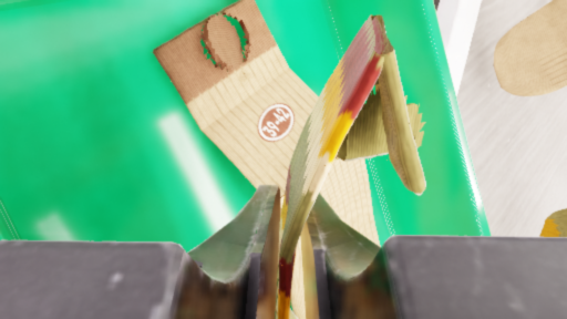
In this picture, how far from the camera is the point at x=186, y=183?
About 208 millimeters from the camera.
What depth does the camera see the green striped sock at pixel x=362, y=126 at?
Looks like 115 millimeters.
For the point at x=286, y=151 and the point at x=366, y=16, whose distance to the camera is larger?
The point at x=366, y=16, it's more distant.
Report the depth value at the point at x=260, y=60.
Its depth is about 230 millimeters.
How far is the point at x=266, y=94 from where the picture was taken?
Around 231 millimeters.
What's the length of the vector from the point at x=302, y=41 to the green striped sock at pixel x=362, y=126?
I get 156 millimeters.
